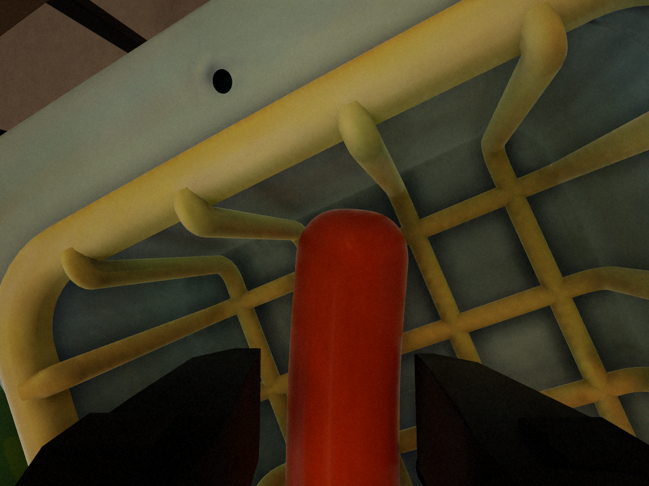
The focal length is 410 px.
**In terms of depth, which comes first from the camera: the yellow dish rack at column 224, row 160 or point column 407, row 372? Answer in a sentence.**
The nearer one is the yellow dish rack at column 224, row 160.

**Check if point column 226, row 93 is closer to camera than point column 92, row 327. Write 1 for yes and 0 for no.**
1

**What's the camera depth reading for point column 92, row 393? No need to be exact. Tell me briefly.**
About 9 cm from the camera.

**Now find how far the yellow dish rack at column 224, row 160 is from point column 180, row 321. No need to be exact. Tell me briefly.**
Somewhere around 6 cm.

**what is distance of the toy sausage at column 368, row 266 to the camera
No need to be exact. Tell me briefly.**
Close to 8 cm.

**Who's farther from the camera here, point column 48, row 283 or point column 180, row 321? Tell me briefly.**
Point column 180, row 321.

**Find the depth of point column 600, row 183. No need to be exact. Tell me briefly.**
Somewhere near 9 cm.

